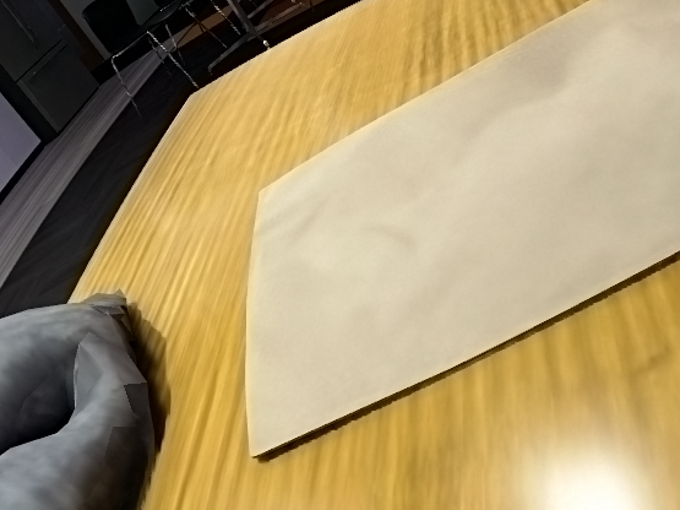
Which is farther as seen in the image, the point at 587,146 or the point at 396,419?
the point at 587,146

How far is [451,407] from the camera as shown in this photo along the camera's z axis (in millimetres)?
102

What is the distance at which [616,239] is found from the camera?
10.6 cm

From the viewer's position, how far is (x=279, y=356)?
0.439 ft

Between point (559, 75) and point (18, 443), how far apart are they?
6.19 inches

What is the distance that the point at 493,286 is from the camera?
11.5cm

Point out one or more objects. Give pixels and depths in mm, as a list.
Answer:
- brown napkin (599,126): 131 mm

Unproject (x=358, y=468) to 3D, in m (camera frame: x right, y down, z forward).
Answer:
(0.003, 0.034, 0.104)

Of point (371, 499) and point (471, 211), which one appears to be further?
point (471, 211)

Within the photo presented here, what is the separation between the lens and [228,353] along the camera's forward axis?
15.0cm

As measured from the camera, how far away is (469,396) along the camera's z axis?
0.334ft

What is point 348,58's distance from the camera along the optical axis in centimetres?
25.3

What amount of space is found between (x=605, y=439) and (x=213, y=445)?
7.8 centimetres

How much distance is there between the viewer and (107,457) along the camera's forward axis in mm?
128

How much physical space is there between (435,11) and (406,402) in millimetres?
180

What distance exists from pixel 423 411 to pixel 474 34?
143mm

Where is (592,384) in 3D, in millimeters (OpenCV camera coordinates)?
(36, 18, 90)

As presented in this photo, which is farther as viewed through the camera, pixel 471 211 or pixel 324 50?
pixel 324 50
